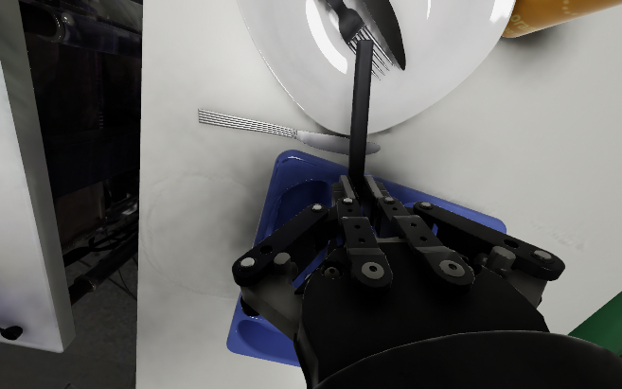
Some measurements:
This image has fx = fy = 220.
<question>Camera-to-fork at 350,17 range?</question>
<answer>Close to 20.1 centimetres.</answer>
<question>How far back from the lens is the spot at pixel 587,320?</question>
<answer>39.5 centimetres or so.</answer>
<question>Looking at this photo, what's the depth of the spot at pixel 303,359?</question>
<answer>Depth: 6.4 centimetres.</answer>
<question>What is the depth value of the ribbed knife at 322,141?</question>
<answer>I'd estimate 25.6 centimetres.</answer>
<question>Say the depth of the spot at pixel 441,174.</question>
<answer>Approximately 27.1 centimetres.</answer>
